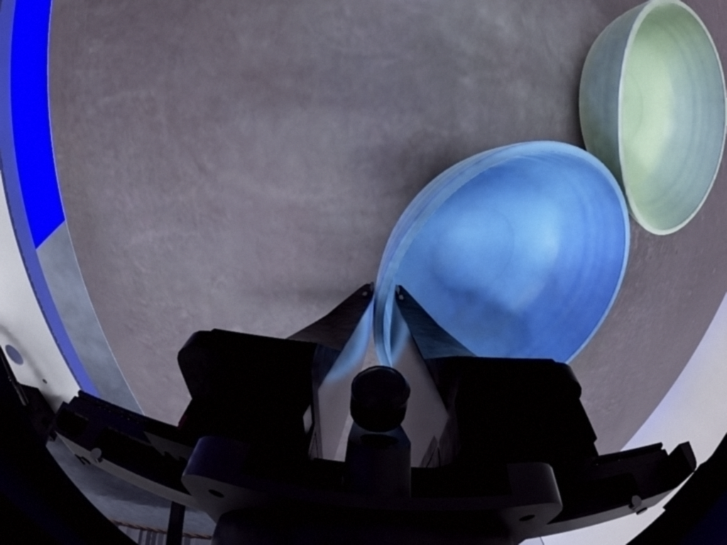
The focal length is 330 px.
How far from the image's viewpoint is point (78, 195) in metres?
0.130

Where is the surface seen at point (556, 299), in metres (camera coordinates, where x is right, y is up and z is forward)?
(0.114, -0.016, 0.175)

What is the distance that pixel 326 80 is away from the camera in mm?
131

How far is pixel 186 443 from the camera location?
0.169ft

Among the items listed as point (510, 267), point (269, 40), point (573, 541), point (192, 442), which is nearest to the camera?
point (192, 442)

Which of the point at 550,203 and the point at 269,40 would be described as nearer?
the point at 269,40

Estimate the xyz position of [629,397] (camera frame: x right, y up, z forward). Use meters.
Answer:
(0.395, -0.185, 0.361)

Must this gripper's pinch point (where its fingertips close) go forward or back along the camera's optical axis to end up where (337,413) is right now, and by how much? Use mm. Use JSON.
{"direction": "back", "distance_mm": 48}

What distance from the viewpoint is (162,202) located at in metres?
0.144

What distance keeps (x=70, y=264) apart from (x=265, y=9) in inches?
48.69

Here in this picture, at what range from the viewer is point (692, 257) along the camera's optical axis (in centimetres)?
24.2

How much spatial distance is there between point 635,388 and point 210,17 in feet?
1.951

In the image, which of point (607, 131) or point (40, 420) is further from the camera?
point (40, 420)

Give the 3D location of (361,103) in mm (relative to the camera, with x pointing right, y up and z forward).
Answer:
(-1, 77, 139)

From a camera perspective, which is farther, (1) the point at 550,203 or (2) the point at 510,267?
(2) the point at 510,267

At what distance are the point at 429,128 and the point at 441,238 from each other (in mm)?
56

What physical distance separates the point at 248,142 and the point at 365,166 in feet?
0.185

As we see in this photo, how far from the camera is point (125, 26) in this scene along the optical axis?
0.097 m

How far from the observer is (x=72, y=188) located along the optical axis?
0.127 meters

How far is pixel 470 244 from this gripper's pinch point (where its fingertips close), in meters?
0.065

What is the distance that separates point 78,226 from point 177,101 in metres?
0.092

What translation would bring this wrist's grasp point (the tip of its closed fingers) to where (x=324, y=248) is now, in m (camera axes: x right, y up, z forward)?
(-0.029, 0.022, 0.034)

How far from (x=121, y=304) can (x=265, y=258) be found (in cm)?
9.9

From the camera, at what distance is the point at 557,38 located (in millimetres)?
130

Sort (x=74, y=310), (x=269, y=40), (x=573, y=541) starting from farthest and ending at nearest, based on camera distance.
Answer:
(x=74, y=310) → (x=573, y=541) → (x=269, y=40)

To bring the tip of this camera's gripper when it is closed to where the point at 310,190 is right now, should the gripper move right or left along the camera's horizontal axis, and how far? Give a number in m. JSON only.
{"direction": "left", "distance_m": 0.034}

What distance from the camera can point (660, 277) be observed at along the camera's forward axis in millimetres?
242
